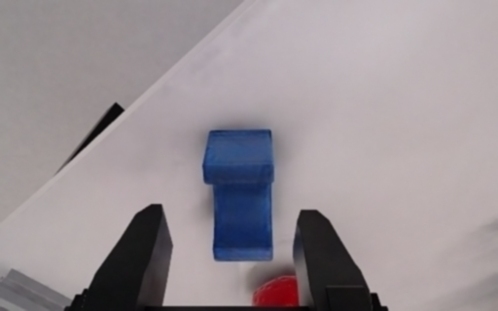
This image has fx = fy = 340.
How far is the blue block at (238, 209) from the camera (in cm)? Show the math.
Actual size ≈ 6.5 cm
Endpoints: (238, 130), (238, 261)
Size in the image = 261 − 130 = 131 px
Depth = focal length × actual size / size in the image = 340 × 6.5 / 131 = 16.9 cm
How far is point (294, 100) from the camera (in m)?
0.155
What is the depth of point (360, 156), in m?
0.172
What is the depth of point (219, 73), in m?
0.148
